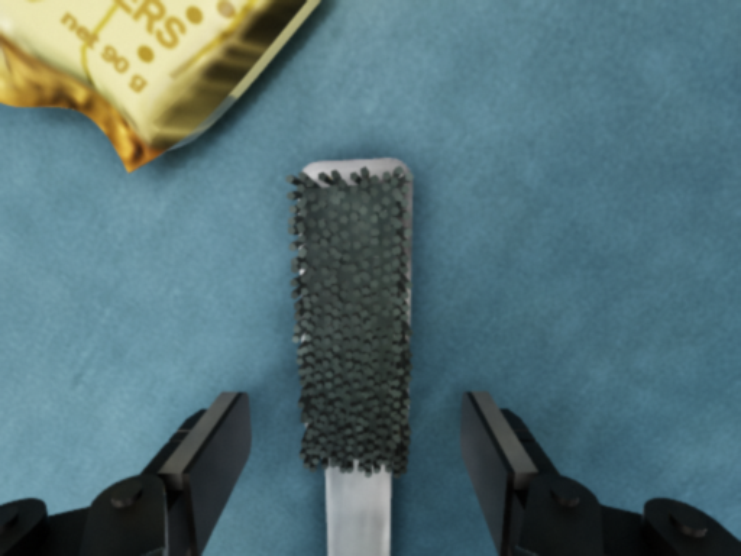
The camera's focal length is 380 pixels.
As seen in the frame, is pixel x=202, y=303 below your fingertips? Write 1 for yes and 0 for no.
0.
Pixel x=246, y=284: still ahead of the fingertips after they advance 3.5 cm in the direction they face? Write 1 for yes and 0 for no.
0
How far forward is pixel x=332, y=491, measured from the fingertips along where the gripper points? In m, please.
Something like 0.012 m.
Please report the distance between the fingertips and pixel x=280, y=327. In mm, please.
Around 42 mm to pixel x=280, y=327.
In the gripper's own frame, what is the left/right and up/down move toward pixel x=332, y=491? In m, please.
Shift 0.009 m left and 0.037 m down.
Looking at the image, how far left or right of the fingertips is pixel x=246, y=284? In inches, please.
Roughly 1.5 in left for pixel x=246, y=284.
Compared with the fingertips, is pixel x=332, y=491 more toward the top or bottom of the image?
Pixel x=332, y=491 is nearer the bottom of the image than the fingertips.
